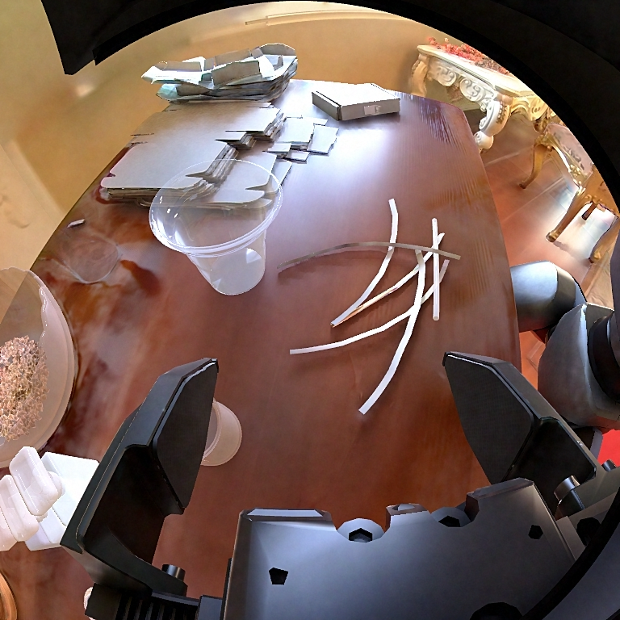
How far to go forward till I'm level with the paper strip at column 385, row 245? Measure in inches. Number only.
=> 8.0
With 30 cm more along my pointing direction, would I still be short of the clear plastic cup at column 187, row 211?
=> no
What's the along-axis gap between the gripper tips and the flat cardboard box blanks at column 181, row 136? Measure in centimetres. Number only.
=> 34.4
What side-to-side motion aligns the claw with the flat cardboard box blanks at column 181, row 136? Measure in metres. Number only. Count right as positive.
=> -0.188
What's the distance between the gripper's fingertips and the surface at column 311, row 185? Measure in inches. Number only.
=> 11.5
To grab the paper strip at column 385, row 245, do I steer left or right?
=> right
